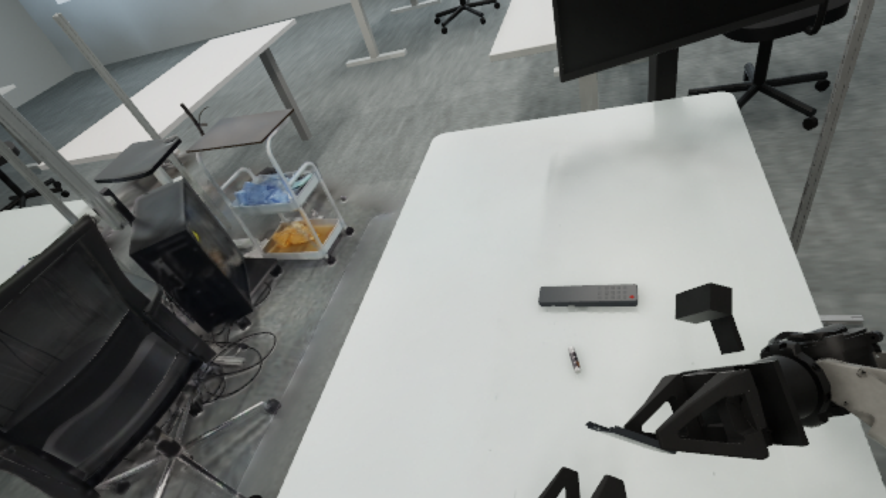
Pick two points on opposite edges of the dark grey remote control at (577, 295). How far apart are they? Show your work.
True span ≈ 15.1 cm
Edge pixels: (538, 297), (637, 294)
Span in the image = √((637 - 538)² + (297 - 294)²) = 99 px
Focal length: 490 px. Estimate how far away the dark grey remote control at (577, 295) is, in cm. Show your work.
Distance from the camera = focal length · true span / span in the image = 490 · 15.1 / 99 = 74.7 cm
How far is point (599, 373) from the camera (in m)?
0.69
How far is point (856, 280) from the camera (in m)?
1.62
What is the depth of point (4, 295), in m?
0.93
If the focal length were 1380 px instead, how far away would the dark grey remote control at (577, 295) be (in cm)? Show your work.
Distance from the camera = focal length · true span / span in the image = 1380 · 15.1 / 99 = 210.5 cm
